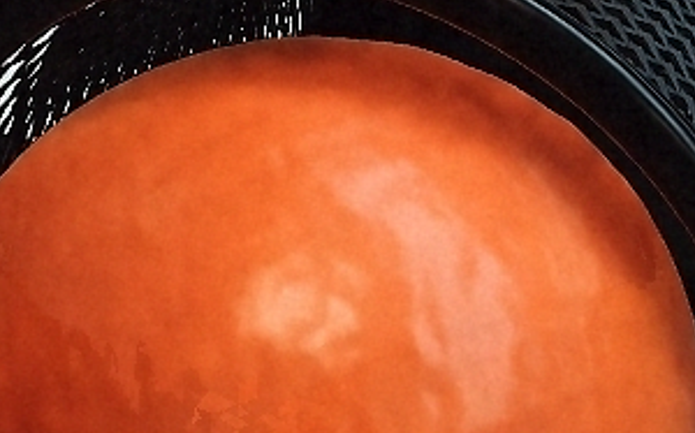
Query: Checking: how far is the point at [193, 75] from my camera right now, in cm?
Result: 13.1 centimetres
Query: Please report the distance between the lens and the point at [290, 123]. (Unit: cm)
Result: 12.1 centimetres
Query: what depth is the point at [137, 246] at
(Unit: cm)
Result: 11.6 centimetres
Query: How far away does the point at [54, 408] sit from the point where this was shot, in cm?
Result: 11.5 centimetres
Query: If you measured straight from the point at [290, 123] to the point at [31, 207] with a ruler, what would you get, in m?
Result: 0.021 metres
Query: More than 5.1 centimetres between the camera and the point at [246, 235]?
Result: Yes
